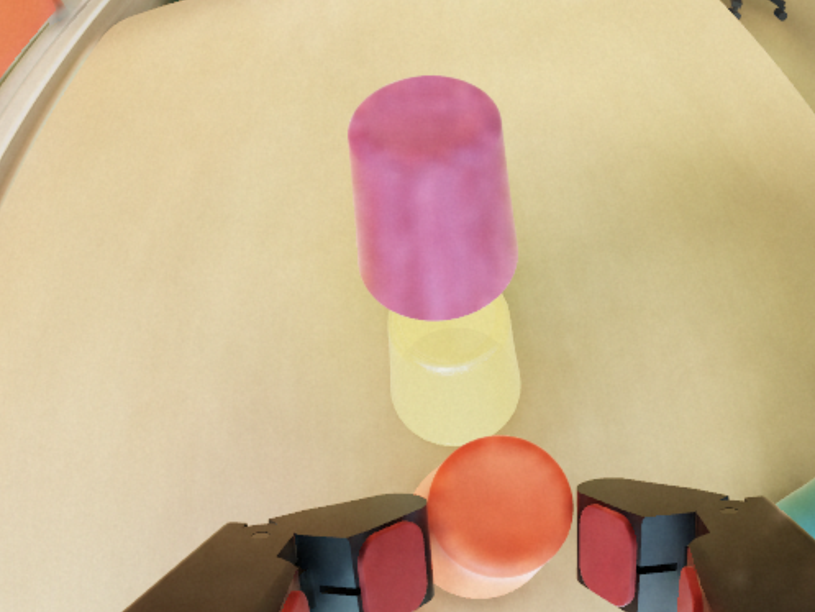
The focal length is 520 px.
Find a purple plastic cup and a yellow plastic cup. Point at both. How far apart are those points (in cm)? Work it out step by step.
Purple plastic cup: pixel (451, 202), depth: about 17.0 cm
Yellow plastic cup: pixel (476, 391), depth: about 23.5 cm
Gap across the image: about 7.1 cm
Depth gap = 23.5 - 17.0 = 6.5 cm
Total distance = sqrt(gap across the image^2 + depth gap^2) = sqrt(7.1^2 + 6.5^2) = 9.6 cm
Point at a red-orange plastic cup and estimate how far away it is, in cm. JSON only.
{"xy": [497, 502], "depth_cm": 18.1}
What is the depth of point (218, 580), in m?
0.107
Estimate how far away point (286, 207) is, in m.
0.364
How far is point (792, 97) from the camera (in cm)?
44.5
